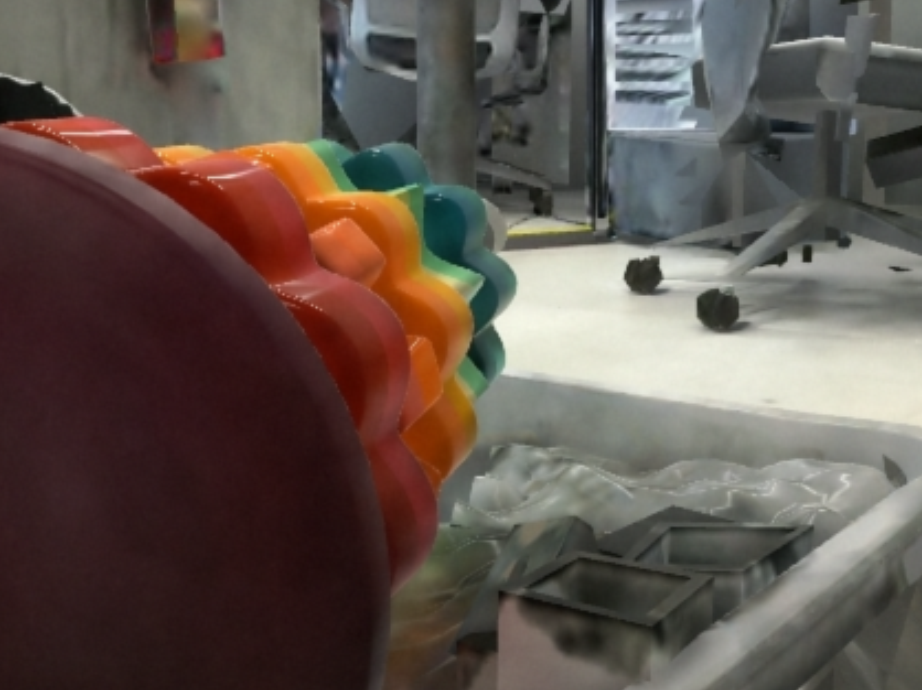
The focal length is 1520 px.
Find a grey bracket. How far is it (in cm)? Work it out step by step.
Pixel: (548, 629)
Edges: (498, 618), (681, 651)
Span in the image = √((681 − 498)² + (651 − 618)²) = 186 px
Actual span ≈ 3.8 cm
Depth = focal length × actual span / span in the image = 1520 × 3.8 / 186 = 31.1 cm
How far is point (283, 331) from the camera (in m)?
0.240
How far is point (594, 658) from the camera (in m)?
0.303
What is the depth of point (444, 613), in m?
0.426
